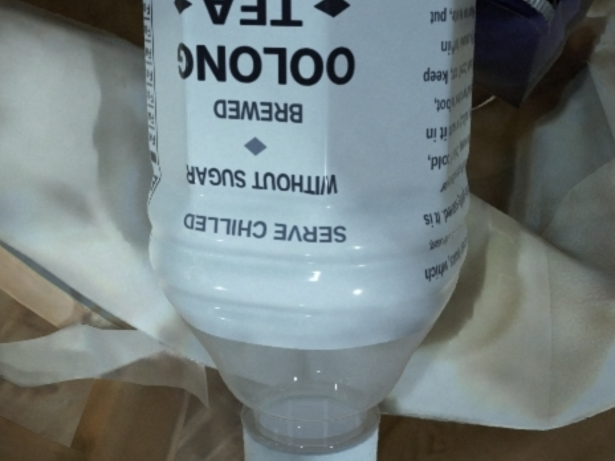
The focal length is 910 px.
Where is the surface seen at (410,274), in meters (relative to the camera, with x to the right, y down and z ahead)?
(0.019, 0.008, 0.170)

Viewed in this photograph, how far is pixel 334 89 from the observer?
156 mm

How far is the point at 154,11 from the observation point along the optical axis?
0.17 meters

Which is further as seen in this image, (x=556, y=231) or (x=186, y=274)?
(x=556, y=231)

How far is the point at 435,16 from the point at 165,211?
2.50 inches

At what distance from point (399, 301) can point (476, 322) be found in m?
0.07

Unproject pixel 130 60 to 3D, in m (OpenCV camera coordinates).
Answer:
(-0.041, -0.040, 0.212)

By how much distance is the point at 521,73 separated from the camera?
259mm

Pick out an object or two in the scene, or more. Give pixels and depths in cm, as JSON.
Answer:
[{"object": "plastic drink bottle", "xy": [353, 149], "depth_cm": 16.1}]

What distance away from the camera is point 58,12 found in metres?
0.27

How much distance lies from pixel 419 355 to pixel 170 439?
0.23 m

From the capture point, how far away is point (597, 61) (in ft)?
1.03

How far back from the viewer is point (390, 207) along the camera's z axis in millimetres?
167

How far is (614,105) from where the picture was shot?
0.913 feet

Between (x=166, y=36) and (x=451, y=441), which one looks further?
(x=451, y=441)

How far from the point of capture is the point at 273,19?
0.15 m

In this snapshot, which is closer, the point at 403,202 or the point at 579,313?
the point at 403,202
